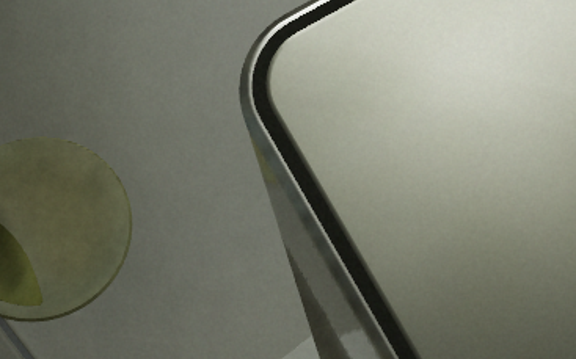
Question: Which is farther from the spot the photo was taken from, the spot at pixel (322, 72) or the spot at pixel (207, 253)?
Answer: the spot at pixel (207, 253)

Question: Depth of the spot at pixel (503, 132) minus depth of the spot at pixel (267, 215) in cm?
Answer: -50.8 cm

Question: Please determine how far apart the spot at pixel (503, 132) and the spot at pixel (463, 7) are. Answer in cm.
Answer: 3.2 cm

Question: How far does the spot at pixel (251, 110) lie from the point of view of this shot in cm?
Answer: 64.8 cm

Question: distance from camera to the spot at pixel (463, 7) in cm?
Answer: 65.0 cm

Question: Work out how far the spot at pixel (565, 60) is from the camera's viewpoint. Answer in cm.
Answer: 64.4 cm

